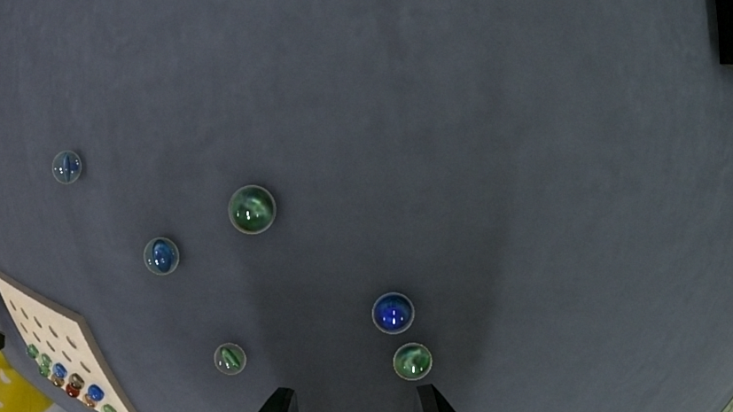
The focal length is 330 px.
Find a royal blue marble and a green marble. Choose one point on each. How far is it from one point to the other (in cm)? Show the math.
Royal blue marble: pixel (392, 317), depth ≈ 9.4 cm
Green marble: pixel (408, 357), depth ≈ 10.2 cm
Difference across the image ≈ 2.0 cm
Depth difference = 10.2 - 9.4 = 0.8 cm
Total distance = √(difference across the image² + depth difference²) = √(2.0² + 0.8²) = 2.2 cm
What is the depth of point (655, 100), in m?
0.075
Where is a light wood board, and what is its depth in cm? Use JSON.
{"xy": [62, 345], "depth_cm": 14.6}
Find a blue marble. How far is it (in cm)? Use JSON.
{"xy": [155, 259], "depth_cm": 9.7}
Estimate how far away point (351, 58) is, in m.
0.084
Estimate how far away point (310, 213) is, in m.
0.099
